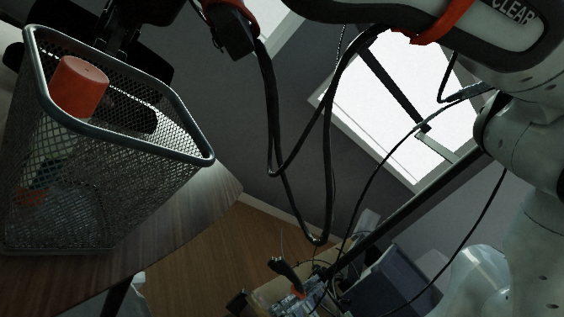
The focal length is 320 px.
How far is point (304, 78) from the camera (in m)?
2.19
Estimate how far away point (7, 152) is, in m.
0.18
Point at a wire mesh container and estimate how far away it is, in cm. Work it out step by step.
Pixel: (48, 224)
Edges: (3, 136), (195, 174)
Size in pixels = sqrt((195 - 3)**2 + (174 - 136)**2) = 196 px
Actual size ~ 11.1 cm
Distance from the camera = focal length * actual size / size in pixels = 320 * 11.1 / 196 = 18.1 cm
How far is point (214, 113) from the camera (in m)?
2.15
